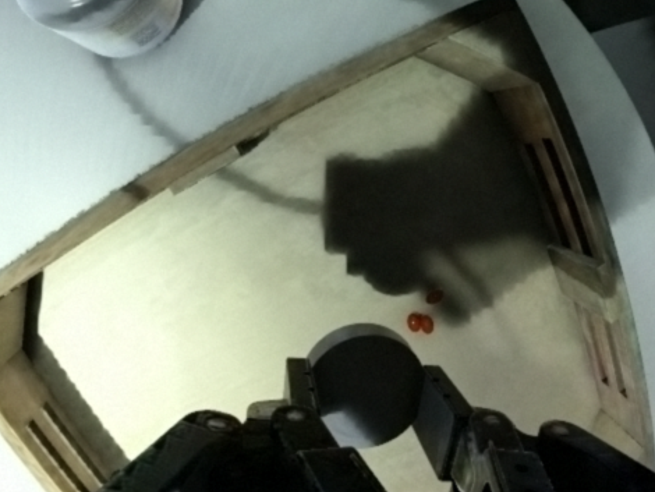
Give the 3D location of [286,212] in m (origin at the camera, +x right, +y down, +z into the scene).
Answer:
(-0.019, -0.016, 0.252)

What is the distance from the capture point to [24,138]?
23.1 cm

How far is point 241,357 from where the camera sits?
0.860 feet

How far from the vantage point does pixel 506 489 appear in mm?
85

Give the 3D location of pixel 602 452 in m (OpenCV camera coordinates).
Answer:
(0.069, 0.047, 0.111)

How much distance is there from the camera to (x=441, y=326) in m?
0.271

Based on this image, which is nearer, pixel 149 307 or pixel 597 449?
pixel 597 449

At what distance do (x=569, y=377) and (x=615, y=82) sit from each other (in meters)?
0.172

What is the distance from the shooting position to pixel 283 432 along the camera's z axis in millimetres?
109

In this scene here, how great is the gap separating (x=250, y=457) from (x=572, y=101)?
248mm

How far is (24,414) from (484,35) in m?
0.272

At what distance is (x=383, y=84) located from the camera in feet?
0.806

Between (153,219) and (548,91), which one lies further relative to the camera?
(153,219)

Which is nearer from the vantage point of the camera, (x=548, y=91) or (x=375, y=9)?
(x=548, y=91)

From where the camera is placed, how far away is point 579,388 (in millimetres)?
290

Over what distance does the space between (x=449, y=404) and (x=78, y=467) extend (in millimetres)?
206

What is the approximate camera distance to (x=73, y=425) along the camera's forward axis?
0.255 m

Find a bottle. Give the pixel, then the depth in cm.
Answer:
(106,11), 16.0 cm
